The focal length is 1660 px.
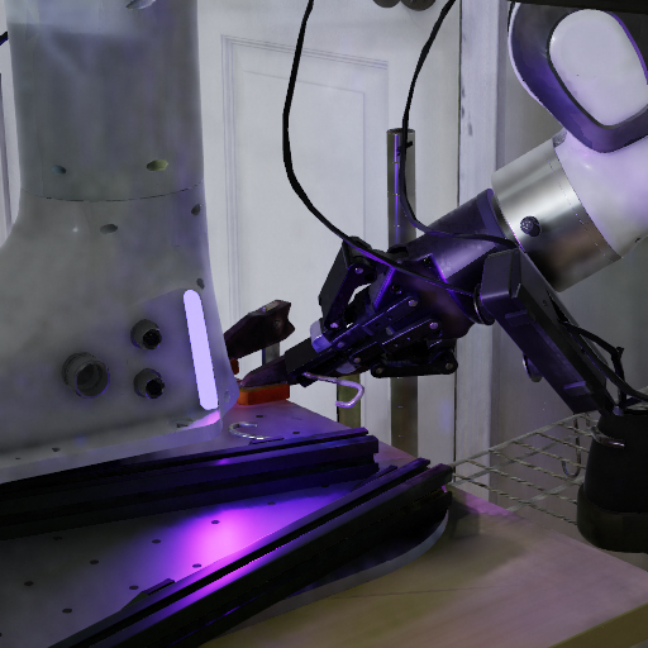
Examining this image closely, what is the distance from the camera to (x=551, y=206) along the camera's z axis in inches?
39.61

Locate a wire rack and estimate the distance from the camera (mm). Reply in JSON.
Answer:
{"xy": [577, 415], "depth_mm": 1525}

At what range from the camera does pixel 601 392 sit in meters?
1.033

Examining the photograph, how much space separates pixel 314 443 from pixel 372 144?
3.124 feet

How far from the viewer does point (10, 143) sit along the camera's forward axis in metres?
2.487

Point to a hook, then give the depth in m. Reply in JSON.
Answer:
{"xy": [339, 403], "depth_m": 1.060}

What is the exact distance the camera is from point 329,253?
2.011 meters

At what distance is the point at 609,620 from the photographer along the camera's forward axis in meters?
0.851

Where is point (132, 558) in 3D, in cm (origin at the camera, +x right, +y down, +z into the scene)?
(-10.5, 12.9, 91.0)

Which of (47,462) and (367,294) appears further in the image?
(367,294)

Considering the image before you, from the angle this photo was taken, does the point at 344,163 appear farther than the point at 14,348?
Yes

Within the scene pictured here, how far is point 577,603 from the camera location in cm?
87.0

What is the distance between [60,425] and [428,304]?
0.851 feet

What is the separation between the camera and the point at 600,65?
37.86 inches

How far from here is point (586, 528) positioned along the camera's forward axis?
126.3 centimetres

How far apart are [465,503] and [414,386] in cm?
34.7

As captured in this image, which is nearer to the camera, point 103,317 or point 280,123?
point 103,317

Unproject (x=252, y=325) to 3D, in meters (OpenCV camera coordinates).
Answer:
(-0.052, 0.001, 1.215)

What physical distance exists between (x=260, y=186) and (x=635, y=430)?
0.936 m
